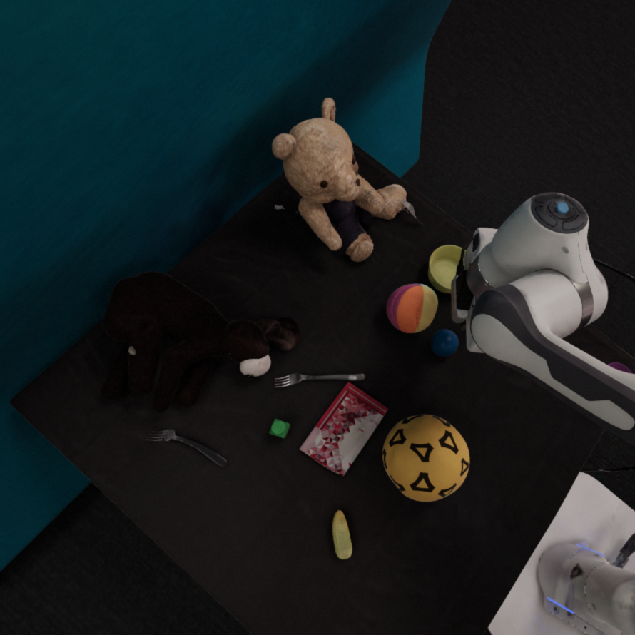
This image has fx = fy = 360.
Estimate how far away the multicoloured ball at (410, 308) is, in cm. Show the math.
Real size ≈ 10.6 cm
Endpoints: (403, 331), (419, 284)
Size in pixels = √((419 - 403)² + (331 - 284)²) = 50 px
Depth = focal length · real size / size in pixels = 360 · 10.6 / 50 = 76.3 cm
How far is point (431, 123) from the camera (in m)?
1.752
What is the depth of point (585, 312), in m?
0.449
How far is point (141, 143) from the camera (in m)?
0.520
